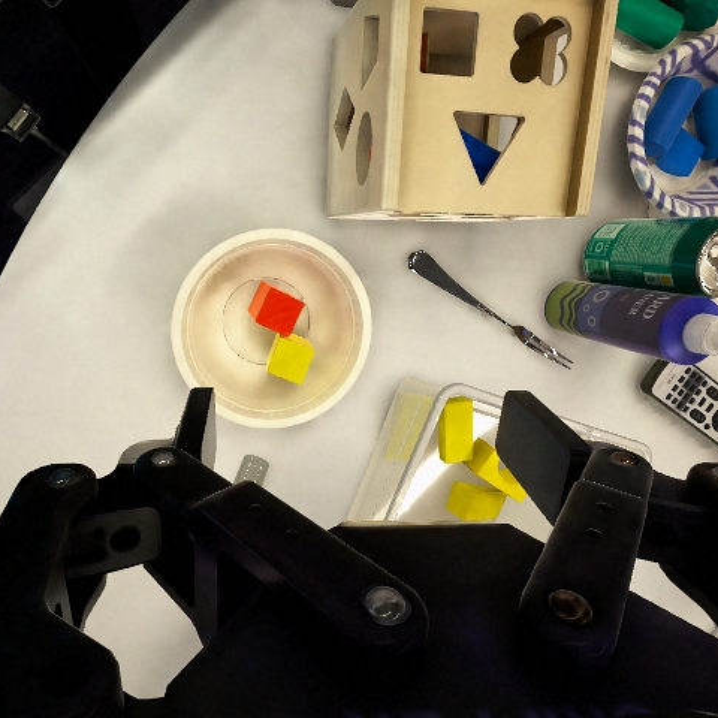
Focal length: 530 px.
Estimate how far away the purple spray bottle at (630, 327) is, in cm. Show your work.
True span ≈ 4.9 cm
Opposite edges: (628, 349), (636, 288)
Span in the image = √((636 - 628)² + (349 - 288)²) = 62 px
Distance = focal length × true span / span in the image = 530 × 4.9 / 62 = 41.9 cm
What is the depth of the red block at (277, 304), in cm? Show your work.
True span ≈ 3.0 cm
Opposite edges: (265, 327), (284, 291)
Span in the image = √((284 - 265)² + (327 - 291)²) = 41 px
Distance = focal length × true span / span in the image = 530 × 3.0 / 41 = 38.8 cm
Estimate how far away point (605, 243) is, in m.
0.471
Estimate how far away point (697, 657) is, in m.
0.073
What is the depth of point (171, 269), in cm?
44.0
